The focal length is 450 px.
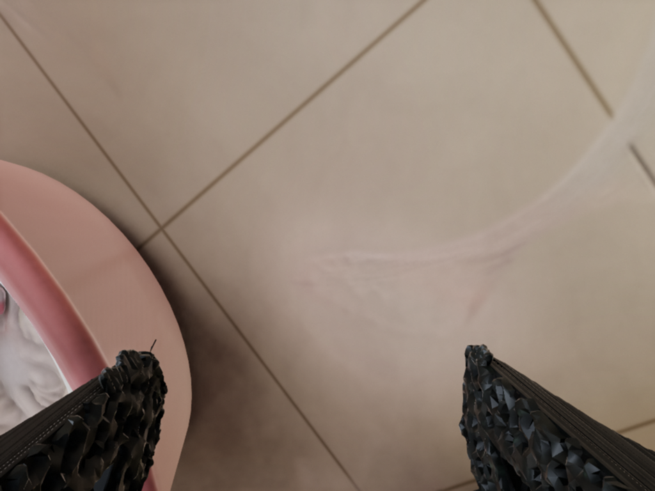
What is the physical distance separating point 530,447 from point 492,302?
25.2 centimetres

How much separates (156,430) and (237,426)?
34.5 centimetres

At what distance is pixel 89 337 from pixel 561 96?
0.932ft

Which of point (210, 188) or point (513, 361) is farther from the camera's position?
point (210, 188)

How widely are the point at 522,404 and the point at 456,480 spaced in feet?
1.101

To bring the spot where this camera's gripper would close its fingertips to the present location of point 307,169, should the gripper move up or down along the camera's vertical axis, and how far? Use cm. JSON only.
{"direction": "up", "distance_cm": 8.1}

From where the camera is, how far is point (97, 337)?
25.8 centimetres

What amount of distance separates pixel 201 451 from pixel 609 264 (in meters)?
0.383

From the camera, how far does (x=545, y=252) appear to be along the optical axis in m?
0.286

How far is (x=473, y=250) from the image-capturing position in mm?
300

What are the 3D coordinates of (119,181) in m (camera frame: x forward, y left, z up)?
(0.373, 0.171, 0.052)

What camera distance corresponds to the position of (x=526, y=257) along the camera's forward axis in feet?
0.955

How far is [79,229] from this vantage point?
312 mm

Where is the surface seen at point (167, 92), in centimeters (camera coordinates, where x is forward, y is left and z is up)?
(33.5, 11.9, 11.3)

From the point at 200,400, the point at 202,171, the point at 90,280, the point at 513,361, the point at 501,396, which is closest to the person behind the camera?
the point at 501,396

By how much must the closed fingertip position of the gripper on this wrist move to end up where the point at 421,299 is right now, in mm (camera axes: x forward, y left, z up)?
(223, -70, -11)

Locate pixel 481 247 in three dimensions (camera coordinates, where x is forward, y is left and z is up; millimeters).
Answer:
(298, -101, -1)

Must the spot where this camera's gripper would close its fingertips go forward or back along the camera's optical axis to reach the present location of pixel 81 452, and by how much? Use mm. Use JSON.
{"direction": "back", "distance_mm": 33}

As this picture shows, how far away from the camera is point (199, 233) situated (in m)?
0.363

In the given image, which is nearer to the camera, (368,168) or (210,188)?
(368,168)

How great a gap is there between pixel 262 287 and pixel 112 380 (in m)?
0.284

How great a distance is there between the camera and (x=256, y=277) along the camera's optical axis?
359 mm

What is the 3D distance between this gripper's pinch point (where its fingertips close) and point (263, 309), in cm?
27.3

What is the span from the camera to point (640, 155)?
0.256m

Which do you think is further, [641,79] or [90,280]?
[90,280]

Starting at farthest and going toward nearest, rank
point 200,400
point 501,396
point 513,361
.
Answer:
point 200,400 → point 513,361 → point 501,396

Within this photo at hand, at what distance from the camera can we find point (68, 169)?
0.385 m
